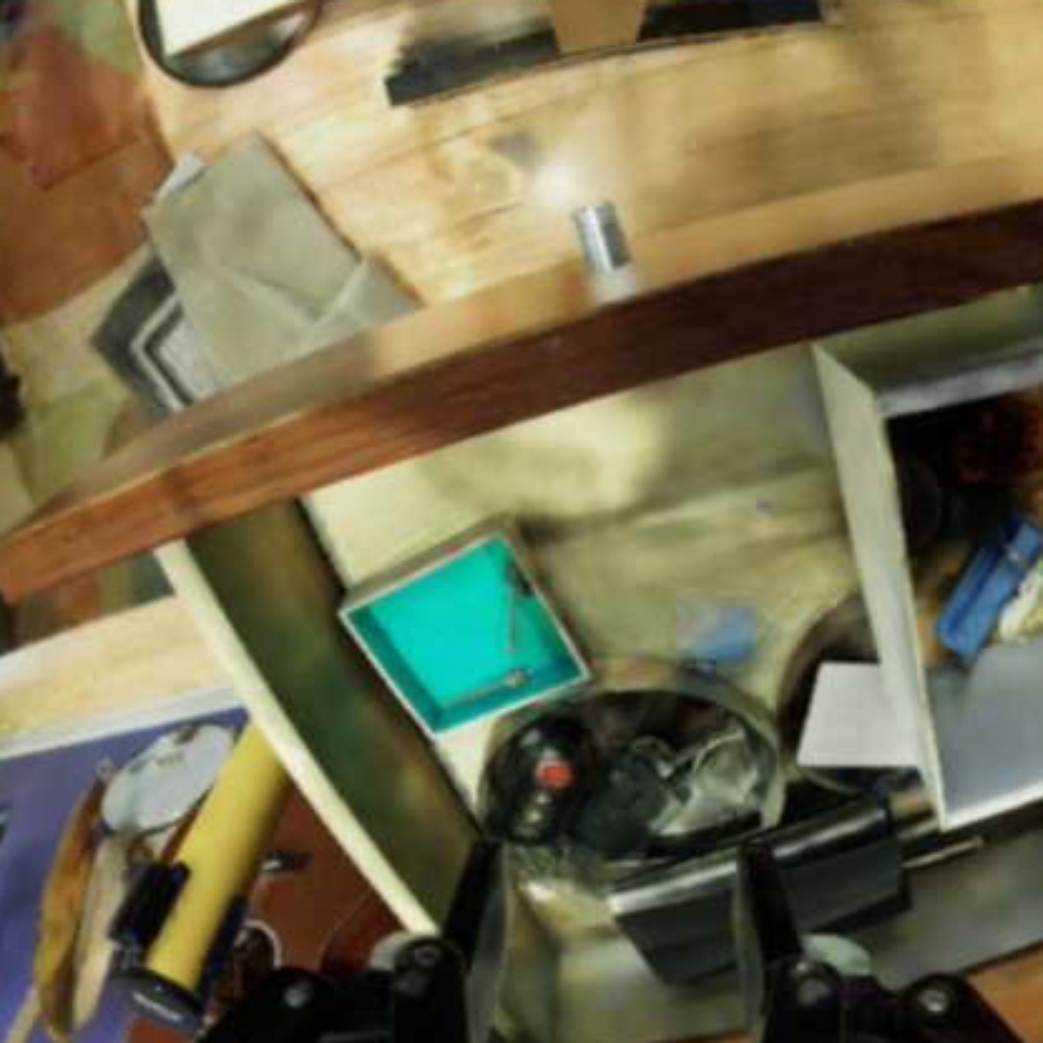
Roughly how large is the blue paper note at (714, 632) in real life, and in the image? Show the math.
Physical size: about 3.2 cm
Opposite edges: (676, 630), (756, 635)
Size in the image = sqrt((756 - 676)^2 + (635 - 630)^2) = 80 px
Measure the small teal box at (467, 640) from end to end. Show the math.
Physical size: about 7.0 cm
Opposite edges: (422, 550), (504, 713)
Size in the image = sqrt((504 - 422)^2 + (713 - 550)^2) = 182 px
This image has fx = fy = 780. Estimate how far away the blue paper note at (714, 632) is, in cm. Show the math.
Distance = focal length * physical size / size in the image = 780 * 3.2 / 80 = 31.2 cm
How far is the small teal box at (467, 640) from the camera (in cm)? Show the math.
Distance = focal length * physical size / size in the image = 780 * 7.0 / 182 = 30.0 cm
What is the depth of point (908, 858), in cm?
36.5
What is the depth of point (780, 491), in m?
0.274
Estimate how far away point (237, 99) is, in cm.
101.4
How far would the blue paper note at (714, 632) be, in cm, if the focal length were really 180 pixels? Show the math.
Distance = focal length * physical size / size in the image = 180 * 3.2 / 80 = 7.2 cm
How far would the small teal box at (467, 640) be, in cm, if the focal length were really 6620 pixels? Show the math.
Distance = focal length * physical size / size in the image = 6620 * 7.0 / 182 = 254.6 cm
